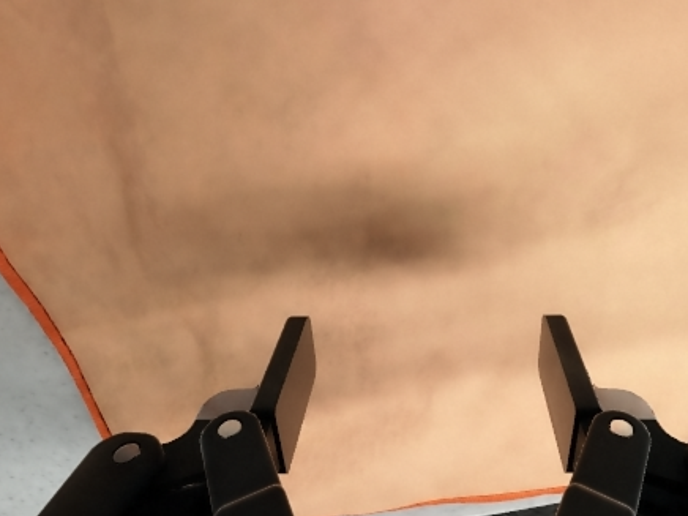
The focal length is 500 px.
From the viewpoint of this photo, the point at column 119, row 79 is 18.1 cm away.
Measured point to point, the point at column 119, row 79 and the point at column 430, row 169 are 10.9 cm apart.
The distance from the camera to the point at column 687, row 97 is 14.6 cm.
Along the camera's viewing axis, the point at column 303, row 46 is 16.5 cm out.
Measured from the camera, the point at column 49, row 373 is 25.0 cm away.
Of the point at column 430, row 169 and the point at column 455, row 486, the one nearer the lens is the point at column 430, row 169.
